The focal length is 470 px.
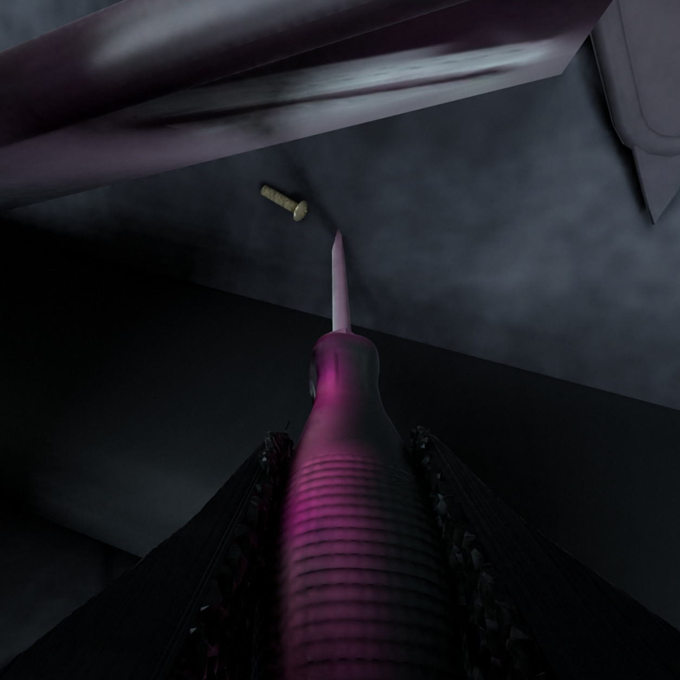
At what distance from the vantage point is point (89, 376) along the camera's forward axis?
214 mm

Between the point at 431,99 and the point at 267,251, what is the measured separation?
12.4 centimetres

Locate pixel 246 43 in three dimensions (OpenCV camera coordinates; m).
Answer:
(-0.022, -0.068, 0.107)

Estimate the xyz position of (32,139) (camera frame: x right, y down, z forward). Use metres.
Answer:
(-0.112, -0.073, 0.170)

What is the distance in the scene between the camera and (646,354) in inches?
9.62

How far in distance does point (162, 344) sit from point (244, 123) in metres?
0.111

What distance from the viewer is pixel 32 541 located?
0.598 ft

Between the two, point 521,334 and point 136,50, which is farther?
point 521,334

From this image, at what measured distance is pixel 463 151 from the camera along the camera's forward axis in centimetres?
23.1

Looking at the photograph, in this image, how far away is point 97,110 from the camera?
0.424 ft

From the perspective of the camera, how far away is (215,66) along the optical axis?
0.114m

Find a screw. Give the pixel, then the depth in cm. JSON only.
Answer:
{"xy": [273, 193], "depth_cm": 26.1}

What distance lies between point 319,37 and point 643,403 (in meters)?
0.243

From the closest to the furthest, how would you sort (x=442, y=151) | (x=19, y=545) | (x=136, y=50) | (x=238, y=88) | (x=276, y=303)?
(x=136, y=50), (x=238, y=88), (x=19, y=545), (x=442, y=151), (x=276, y=303)

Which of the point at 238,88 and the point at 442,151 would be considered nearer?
the point at 238,88

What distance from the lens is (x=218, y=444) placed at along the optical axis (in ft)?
0.633

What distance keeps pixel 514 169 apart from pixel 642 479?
150 millimetres

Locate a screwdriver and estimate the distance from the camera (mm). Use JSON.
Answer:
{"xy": [350, 623], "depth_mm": 54}

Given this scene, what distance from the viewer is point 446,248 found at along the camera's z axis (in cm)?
25.2
